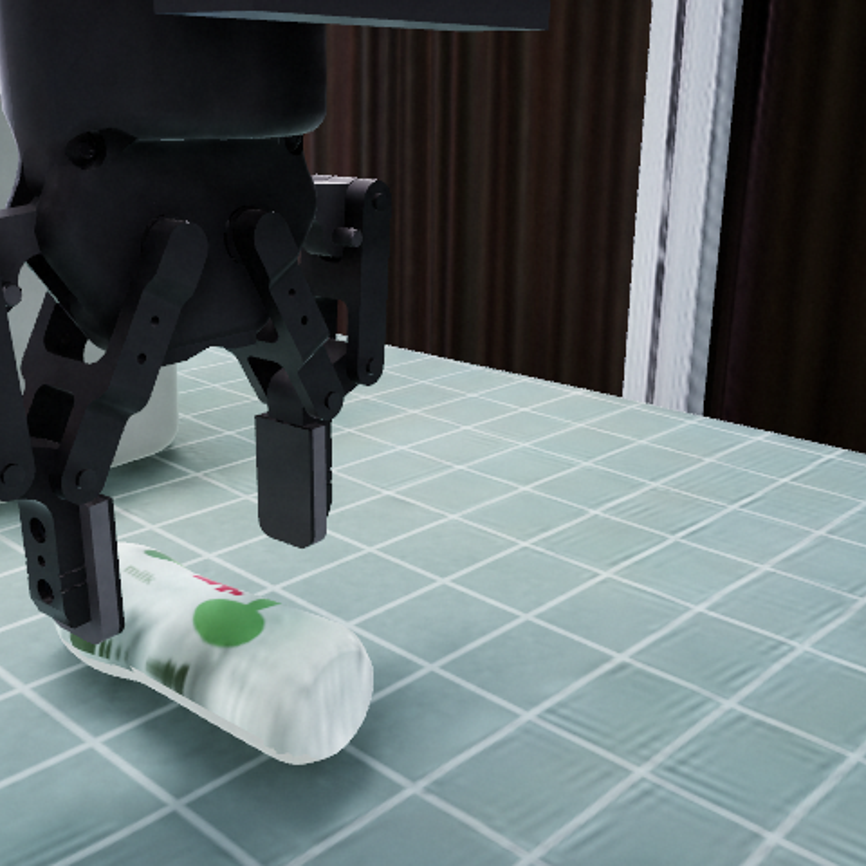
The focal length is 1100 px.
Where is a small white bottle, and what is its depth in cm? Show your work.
Location: (199, 659)
Edges: (189, 710), (248, 592)
Size in pixels = √((248 − 189)² + (710 − 592)²) = 132 px
Physical size ≈ 3.5 cm
Distance from the camera = focal length × physical size ÷ size in pixels = 1100 × 3.5 ÷ 132 = 29.2 cm
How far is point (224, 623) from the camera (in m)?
0.291
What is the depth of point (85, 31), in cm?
22.2
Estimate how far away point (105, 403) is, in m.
0.248
